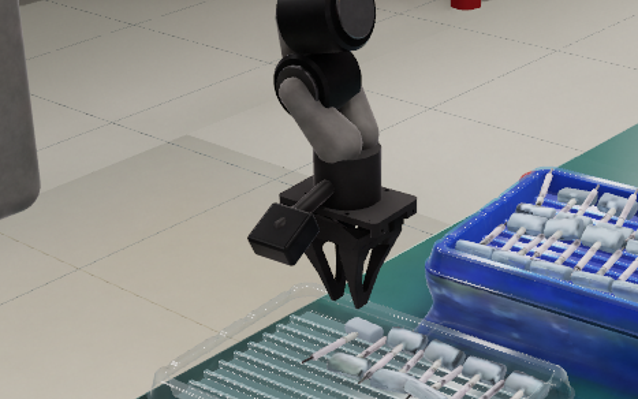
| depth of point column 299, row 28 | 114.4 cm. |
| estimated depth of point column 320, row 82 | 116.0 cm. |
| point column 320, row 82 ↔ point column 23, row 280 distance | 199.6 cm. |
| which nearer point column 23, row 280 or point column 340, row 354 | Point column 340, row 354. |
